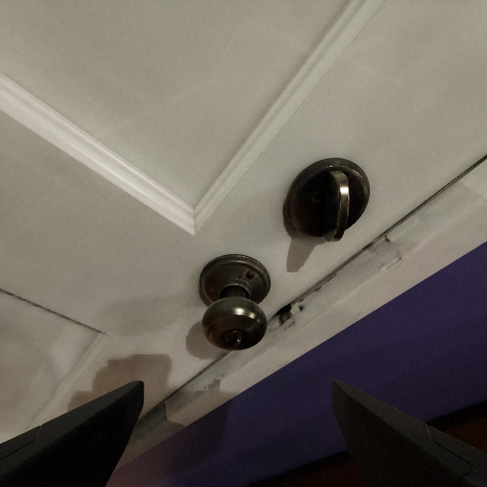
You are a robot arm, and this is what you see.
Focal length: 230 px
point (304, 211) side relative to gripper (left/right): right
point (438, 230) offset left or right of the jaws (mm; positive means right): 148
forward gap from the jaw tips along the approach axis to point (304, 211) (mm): 77
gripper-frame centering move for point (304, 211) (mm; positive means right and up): [49, 89]
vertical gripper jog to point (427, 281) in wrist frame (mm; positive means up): 30
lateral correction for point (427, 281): right
